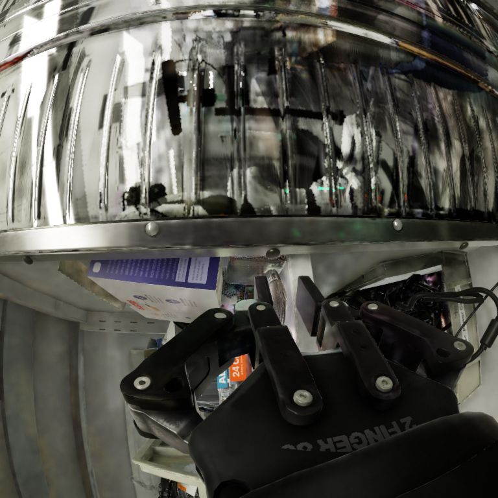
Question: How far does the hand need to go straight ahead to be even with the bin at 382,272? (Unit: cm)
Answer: For the fingertips to be even with the bin at 382,272, the arm must advance 11.0 cm.

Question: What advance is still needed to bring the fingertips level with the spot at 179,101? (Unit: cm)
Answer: The forward distance from the fingertips along the gripper's pointing direction to the spot at 179,101 is 1.6 cm.

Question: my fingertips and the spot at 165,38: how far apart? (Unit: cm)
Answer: From the end effector fingertips to the spot at 165,38 it is 19.3 cm.

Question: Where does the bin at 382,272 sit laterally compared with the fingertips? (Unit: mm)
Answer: To line the gripper up with the bin at 382,272, it needs to move 151 mm to the right.

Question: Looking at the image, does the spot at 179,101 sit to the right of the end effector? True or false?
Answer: False

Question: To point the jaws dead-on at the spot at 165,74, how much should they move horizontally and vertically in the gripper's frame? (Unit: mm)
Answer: Aligning the claw with the spot at 165,74 in the gripper frame takes 73 mm to the left and 141 mm up.

